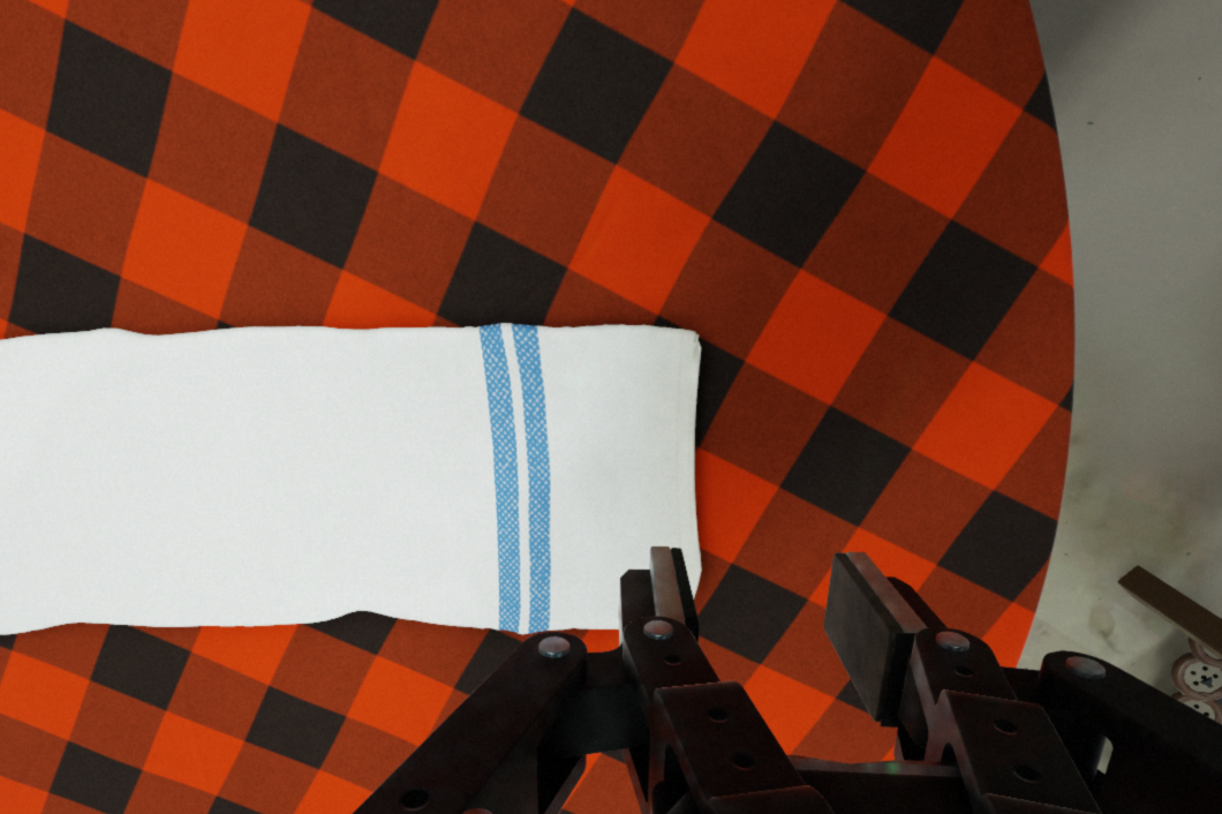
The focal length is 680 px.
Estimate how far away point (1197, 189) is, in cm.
91.7
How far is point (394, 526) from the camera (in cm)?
30.2
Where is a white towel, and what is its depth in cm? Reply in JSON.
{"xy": [55, 512], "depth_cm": 30.7}
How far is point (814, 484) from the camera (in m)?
0.293
